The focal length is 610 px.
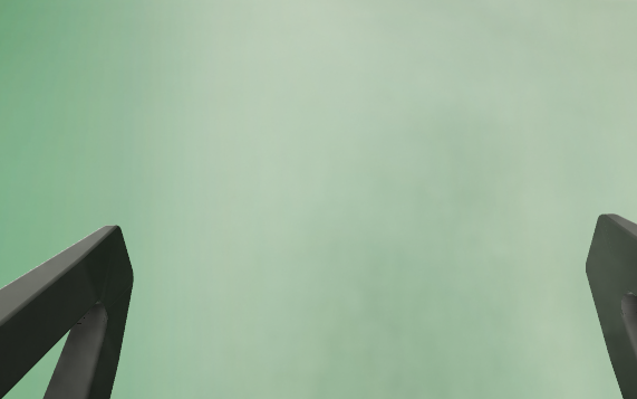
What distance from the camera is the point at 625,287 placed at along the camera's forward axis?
4.11 inches

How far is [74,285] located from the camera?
0.097 metres

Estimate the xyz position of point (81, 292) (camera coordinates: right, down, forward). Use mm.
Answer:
(-38, 15, 100)

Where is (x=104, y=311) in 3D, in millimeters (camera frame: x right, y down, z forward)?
(-38, 19, 109)

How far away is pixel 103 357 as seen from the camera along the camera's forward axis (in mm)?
109

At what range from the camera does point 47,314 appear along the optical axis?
89 millimetres

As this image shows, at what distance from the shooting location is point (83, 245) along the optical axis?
0.343ft

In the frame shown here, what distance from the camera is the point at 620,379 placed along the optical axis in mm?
109

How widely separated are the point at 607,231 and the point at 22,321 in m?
0.096

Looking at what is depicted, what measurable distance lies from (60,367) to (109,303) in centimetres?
1.3

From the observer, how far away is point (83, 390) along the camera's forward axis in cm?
10.3

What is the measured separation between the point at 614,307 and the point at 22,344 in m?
0.095

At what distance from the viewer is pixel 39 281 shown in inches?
3.55

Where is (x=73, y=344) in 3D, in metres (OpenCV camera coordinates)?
(-0.043, 0.025, 0.108)

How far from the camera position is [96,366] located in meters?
0.106
